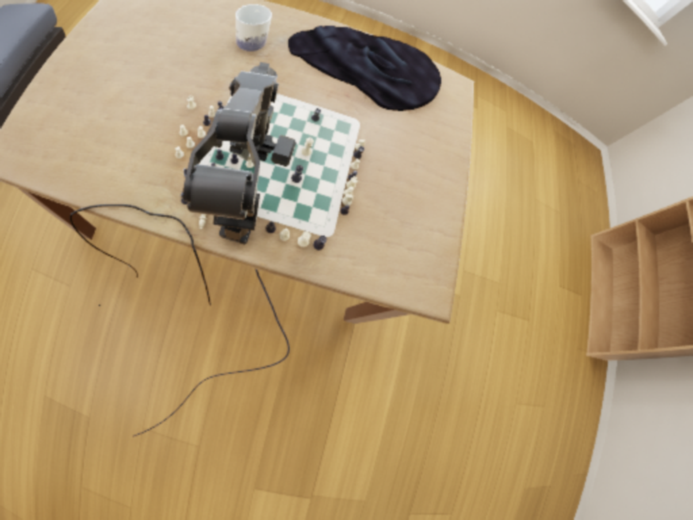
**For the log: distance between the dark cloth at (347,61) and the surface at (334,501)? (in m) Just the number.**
1.74

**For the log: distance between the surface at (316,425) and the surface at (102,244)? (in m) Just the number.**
1.25

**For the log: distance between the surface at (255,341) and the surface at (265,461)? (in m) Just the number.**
0.53

